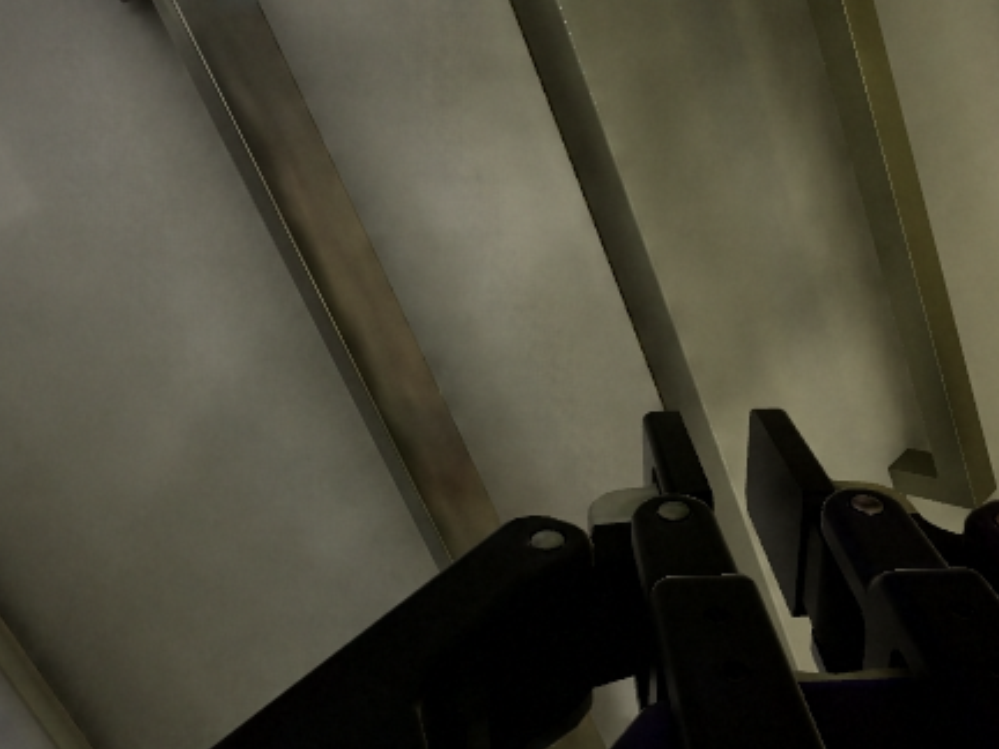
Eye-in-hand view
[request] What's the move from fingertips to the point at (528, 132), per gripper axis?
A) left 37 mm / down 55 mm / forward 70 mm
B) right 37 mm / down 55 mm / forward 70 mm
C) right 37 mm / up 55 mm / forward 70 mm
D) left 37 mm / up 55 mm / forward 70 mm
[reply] D
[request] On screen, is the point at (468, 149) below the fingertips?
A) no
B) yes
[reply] A
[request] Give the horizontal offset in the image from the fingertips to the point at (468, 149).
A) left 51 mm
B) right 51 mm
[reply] A
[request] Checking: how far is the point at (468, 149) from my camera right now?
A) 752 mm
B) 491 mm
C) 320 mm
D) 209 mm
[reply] D
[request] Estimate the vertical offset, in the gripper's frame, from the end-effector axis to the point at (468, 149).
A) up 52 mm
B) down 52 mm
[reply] A
